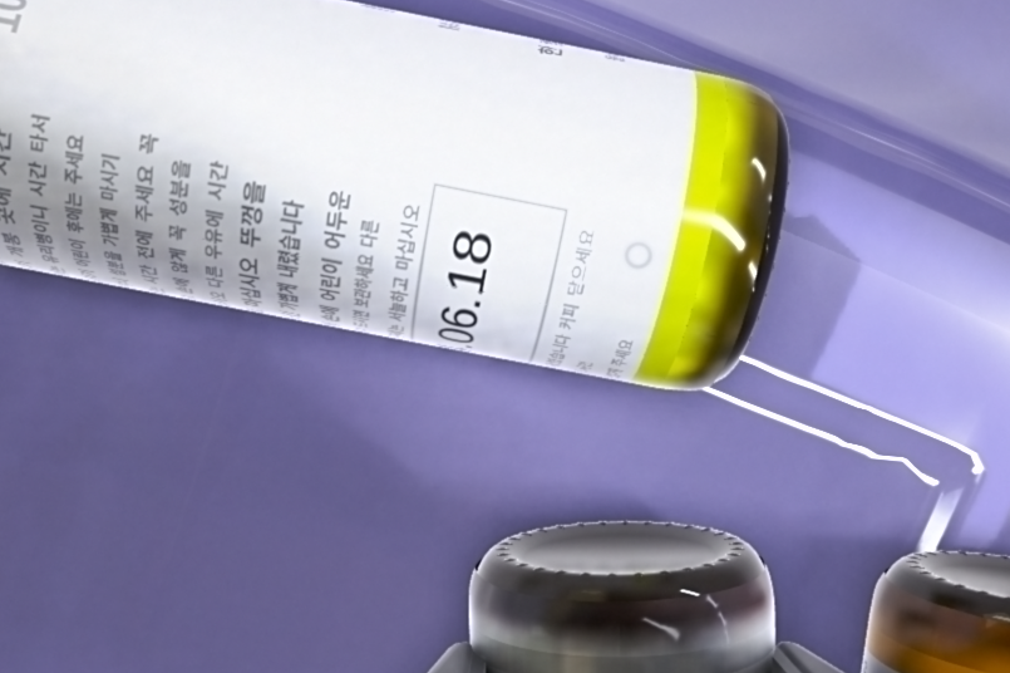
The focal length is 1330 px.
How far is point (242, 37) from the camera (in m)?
0.090
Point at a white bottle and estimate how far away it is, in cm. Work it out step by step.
Position in the image: (523, 187)
Endpoints: (284, 317), (347, 1)
Size in the image = √((347 − 284)² + (317 − 1)²) = 322 px
Real size ≈ 2.3 cm
Distance = focal length × real size / size in the image = 1330 × 2.3 / 322 = 9.5 cm
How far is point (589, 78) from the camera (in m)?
0.093
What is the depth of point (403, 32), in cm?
9.3
